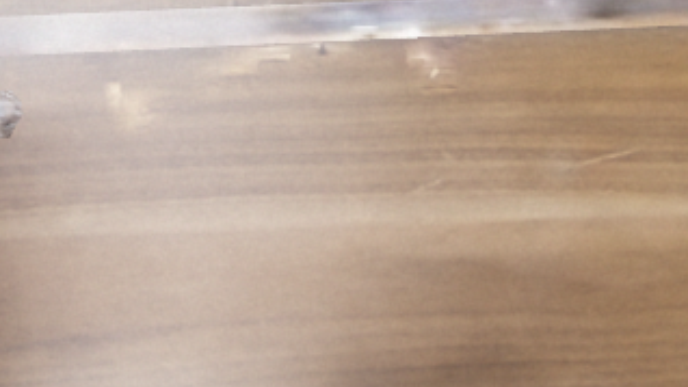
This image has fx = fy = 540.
<question>From the camera, how far is point (x=576, y=379) (m)? Round it.</question>
<answer>approximately 0.17 meters</answer>
<question>What's the distance to point (x=522, y=65) from the camera position (m)? Round it.</question>
<answer>approximately 0.23 meters</answer>
<question>Judging by depth only, is point (x=262, y=154) nearer to the viewer than point (x=474, y=359)? Answer yes or no.</question>
<answer>no</answer>
<question>depth of point (x=422, y=329)
Measure in m. Round it.</question>
<answer>approximately 0.18 meters</answer>
